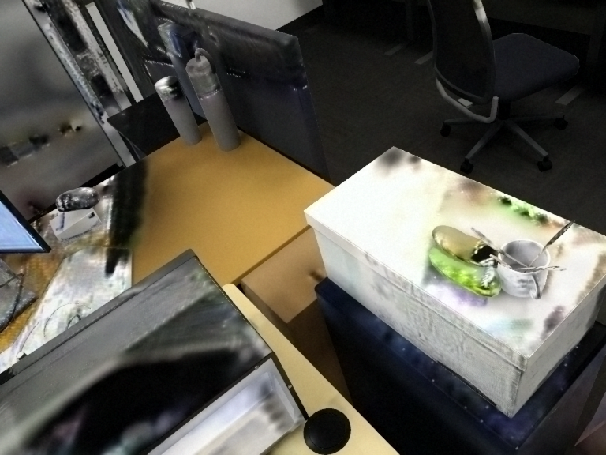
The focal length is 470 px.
The actual distance between the point at (x=2, y=262) and the point at (x=114, y=321) is close to 89.4 centimeters.
The photo places the point at (x=538, y=293) at a depth of 70.1 centimeters.
The point at (x=424, y=252) appears at a camera distance of 87.2 centimeters.
Between the point at (x=403, y=190) and the point at (x=424, y=252), the distance is 18.4 centimeters.
From where the picture was taken, the point at (x=311, y=355) is about 132.3 centimeters away.
In terms of distance to the camera, between the point at (x=403, y=190) and the point at (x=2, y=262) the larger belongs to the point at (x=2, y=262).
Of the point at (x=114, y=321) and the point at (x=424, y=445), the more remote from the camera is the point at (x=424, y=445).
